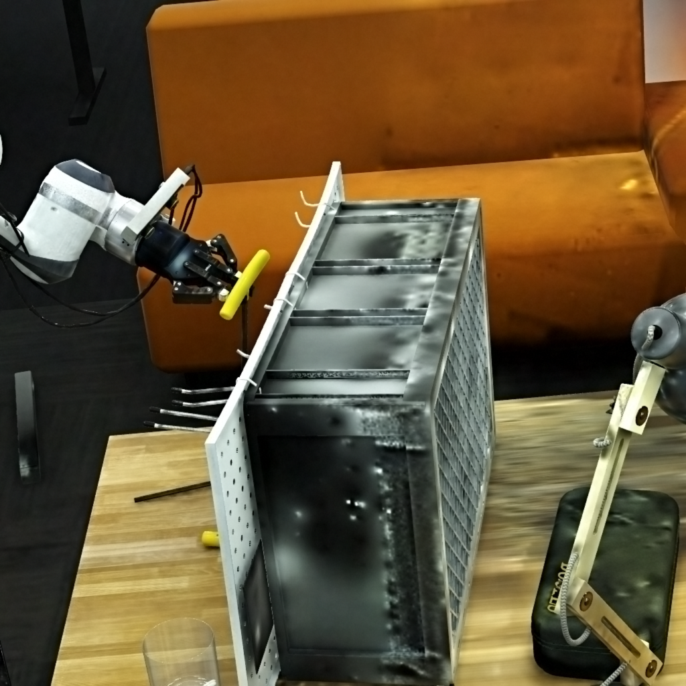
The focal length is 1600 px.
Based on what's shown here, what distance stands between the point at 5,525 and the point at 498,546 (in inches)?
72.74

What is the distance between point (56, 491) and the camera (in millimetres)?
3840

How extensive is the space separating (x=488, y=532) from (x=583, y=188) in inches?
81.13

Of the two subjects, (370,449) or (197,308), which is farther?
(197,308)

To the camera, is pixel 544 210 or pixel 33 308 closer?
pixel 33 308

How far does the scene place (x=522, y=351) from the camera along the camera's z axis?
423.9 centimetres

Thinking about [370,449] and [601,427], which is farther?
[601,427]

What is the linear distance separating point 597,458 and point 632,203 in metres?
1.761

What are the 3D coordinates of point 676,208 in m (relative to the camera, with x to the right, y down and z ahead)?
(0.798, -0.323, 3.832)

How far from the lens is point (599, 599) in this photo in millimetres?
1687

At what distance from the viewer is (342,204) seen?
227.5cm

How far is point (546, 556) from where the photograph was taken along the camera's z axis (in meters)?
2.024

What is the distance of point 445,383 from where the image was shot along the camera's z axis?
6.281ft

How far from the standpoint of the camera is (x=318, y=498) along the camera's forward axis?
6.029 ft

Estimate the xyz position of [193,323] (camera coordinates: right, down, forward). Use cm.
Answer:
(-37.4, -5.0, 402.2)

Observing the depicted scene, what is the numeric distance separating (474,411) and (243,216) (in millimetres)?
2072

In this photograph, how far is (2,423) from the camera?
416.9cm
